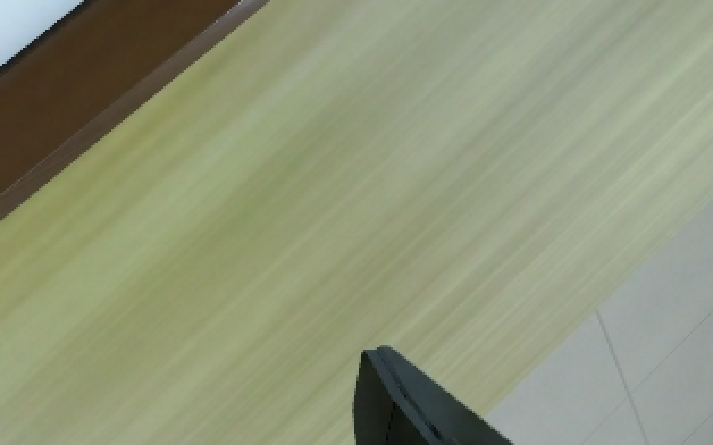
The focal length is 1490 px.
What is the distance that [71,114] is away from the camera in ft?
0.98

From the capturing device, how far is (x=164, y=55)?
1.002 ft

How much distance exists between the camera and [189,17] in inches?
12.10

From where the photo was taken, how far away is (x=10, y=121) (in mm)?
296

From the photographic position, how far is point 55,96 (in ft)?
0.98

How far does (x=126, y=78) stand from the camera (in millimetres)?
303

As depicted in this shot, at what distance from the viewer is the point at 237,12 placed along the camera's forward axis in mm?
312
